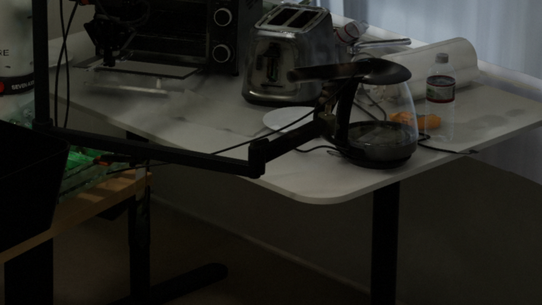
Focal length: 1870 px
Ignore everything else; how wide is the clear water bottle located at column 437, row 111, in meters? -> Around 0.06 metres, I'd say.
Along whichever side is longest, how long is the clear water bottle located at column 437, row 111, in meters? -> It's about 0.18 metres long.
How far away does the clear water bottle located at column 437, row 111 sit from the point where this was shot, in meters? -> It's 4.05 metres away.
